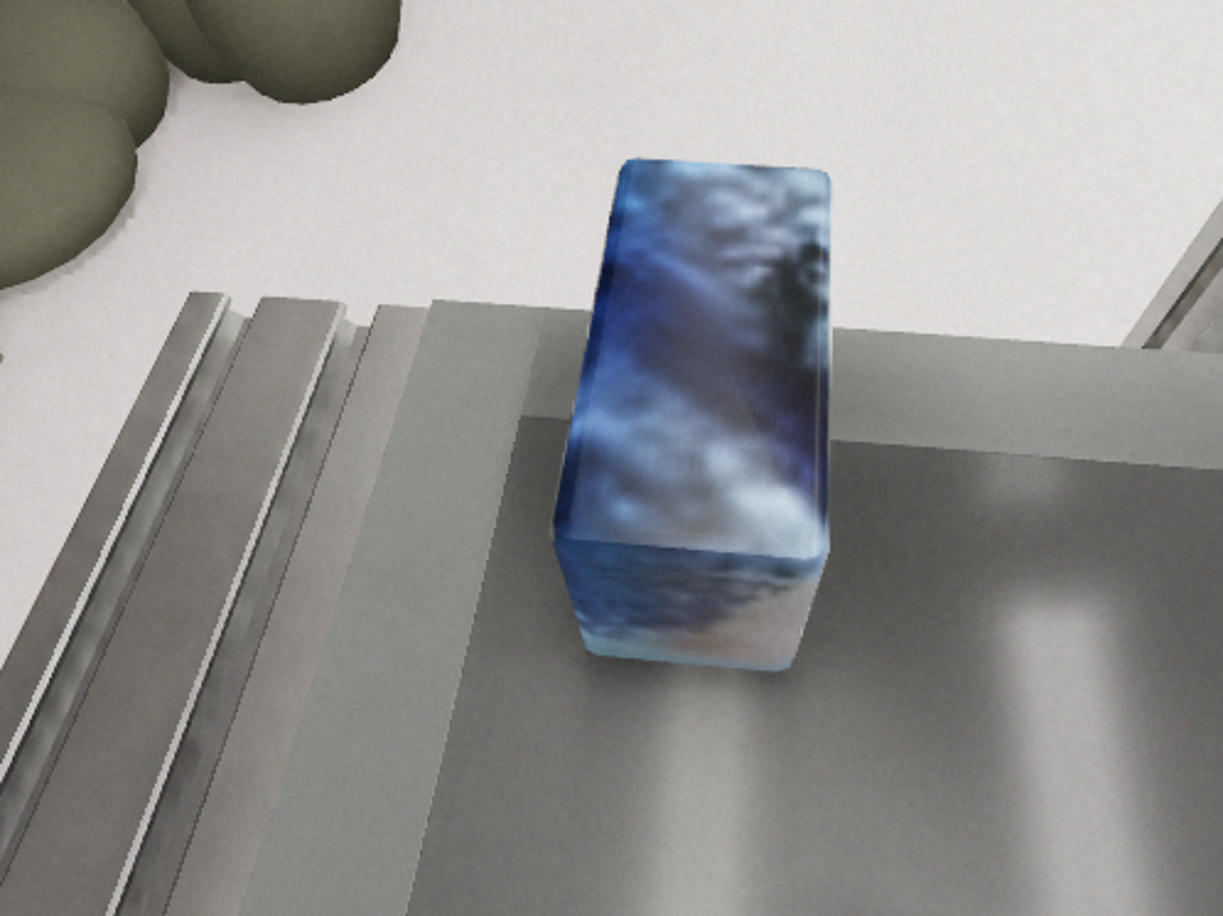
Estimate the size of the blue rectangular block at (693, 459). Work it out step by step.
Real size ~ 9.0 cm
Endpoints: (682, 662), (711, 162)
Size in pixels = sqrt((711 - 682)**2 + (662 - 162)**2) = 501 px
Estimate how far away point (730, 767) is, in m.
0.155
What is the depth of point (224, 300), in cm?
21.6
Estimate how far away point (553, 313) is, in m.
0.208
